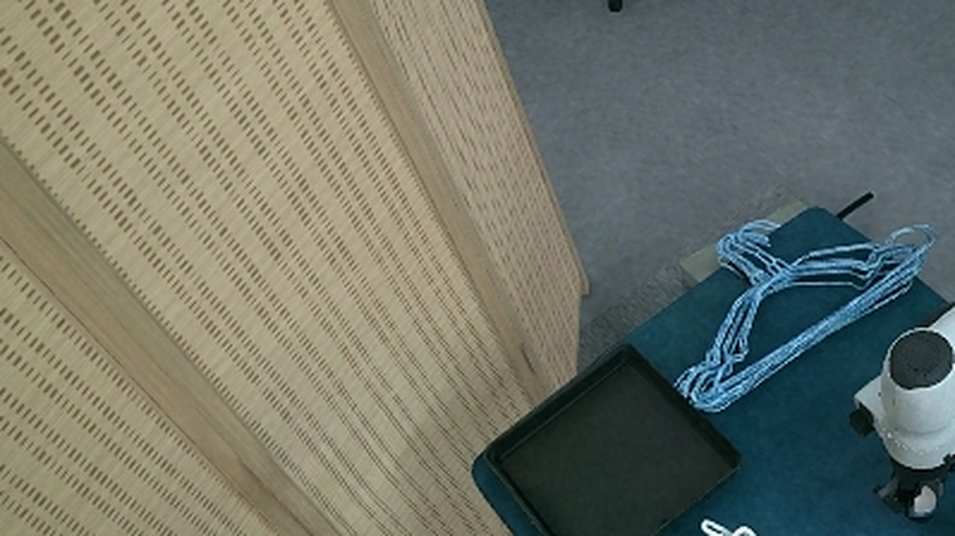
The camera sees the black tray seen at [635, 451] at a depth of 1.73 m.
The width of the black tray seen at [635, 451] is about 0.28 m.
